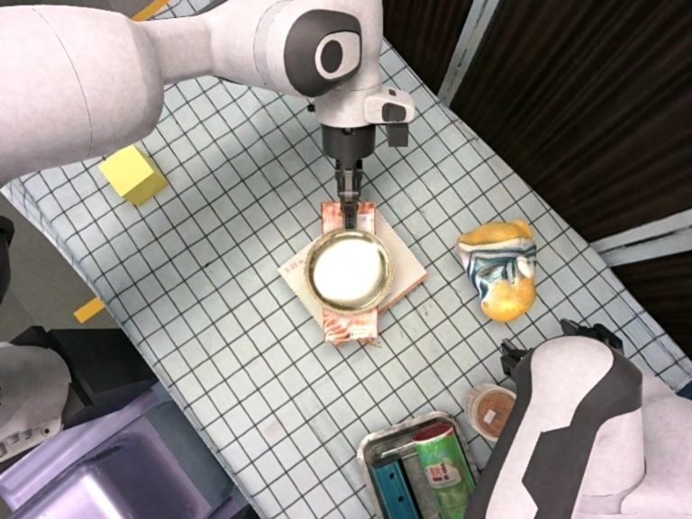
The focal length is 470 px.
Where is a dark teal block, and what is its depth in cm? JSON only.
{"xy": [392, 484], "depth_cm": 74.4}
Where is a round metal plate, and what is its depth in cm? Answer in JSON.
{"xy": [340, 277], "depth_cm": 73.7}
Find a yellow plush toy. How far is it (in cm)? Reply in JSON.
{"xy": [507, 281], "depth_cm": 74.2}
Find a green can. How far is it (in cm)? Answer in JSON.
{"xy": [459, 493], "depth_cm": 72.3}
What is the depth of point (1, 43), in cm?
29.1
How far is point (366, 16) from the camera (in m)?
0.53
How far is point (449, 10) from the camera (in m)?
0.92
